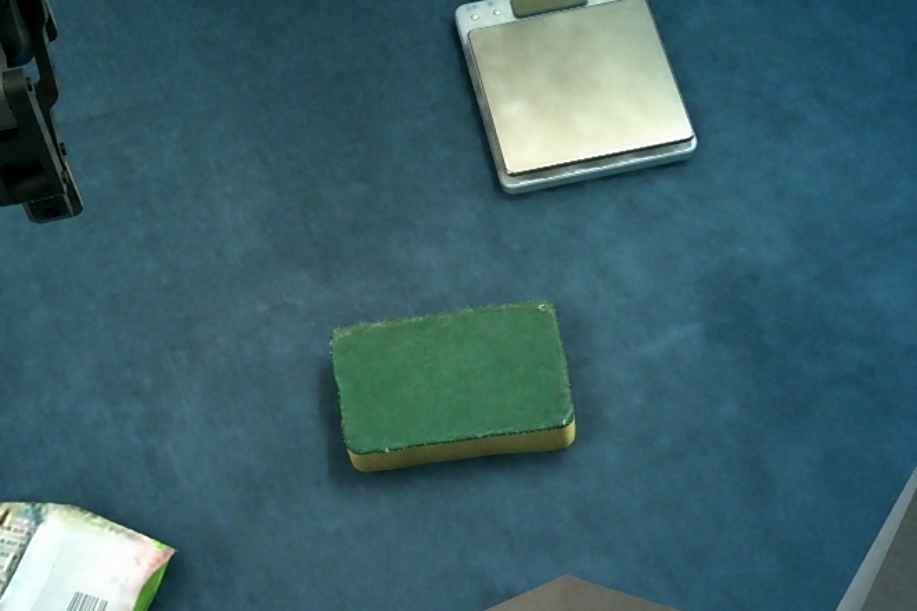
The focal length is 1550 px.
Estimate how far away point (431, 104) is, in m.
0.832
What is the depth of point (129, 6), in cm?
88.2
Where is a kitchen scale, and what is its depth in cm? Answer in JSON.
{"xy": [536, 87], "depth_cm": 81.1}
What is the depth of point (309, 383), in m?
0.757
